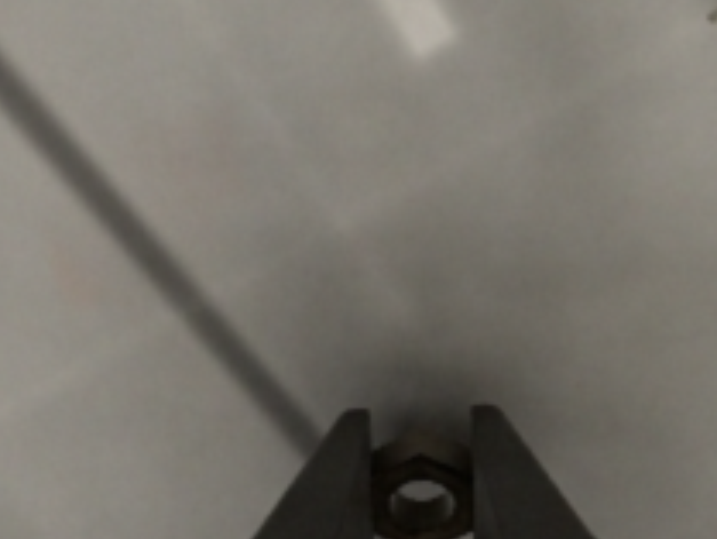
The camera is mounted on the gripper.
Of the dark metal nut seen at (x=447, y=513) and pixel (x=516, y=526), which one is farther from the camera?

the dark metal nut seen at (x=447, y=513)

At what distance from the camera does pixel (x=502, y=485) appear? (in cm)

8.9 centimeters

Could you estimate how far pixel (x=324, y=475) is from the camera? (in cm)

9.3 centimeters

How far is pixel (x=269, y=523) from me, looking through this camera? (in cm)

8.4 centimeters

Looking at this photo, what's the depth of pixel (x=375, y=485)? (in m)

0.111 meters

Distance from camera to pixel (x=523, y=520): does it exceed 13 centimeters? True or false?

false

